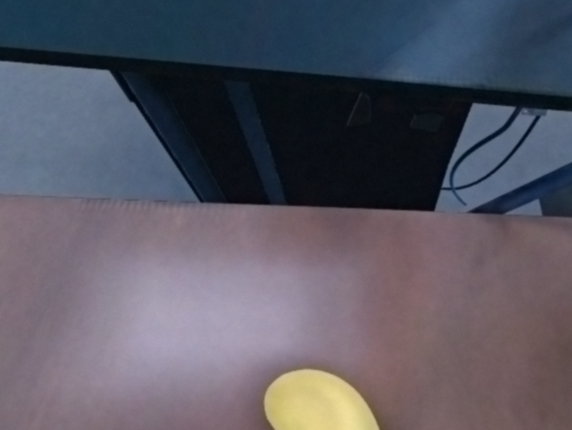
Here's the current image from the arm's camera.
1. Which is at a greater distance from the camera, pixel 334,358 or pixel 172,285?
Pixel 172,285.
2. Is pixel 152,299 more distant from the camera than 10 cm?
Yes.
3. How far is pixel 152,299 away from pixel 523,398 in centimeters?
16.9 cm.
4. Who is nearer to the camera, pixel 324,349 or pixel 25,299?
Pixel 324,349.
5. Would pixel 163,404 be more than 9 cm from the camera in this shot?
Yes.
6. how far away is pixel 172,285 from pixel 25,299
Report lengths in centimeters.
6.5 cm.
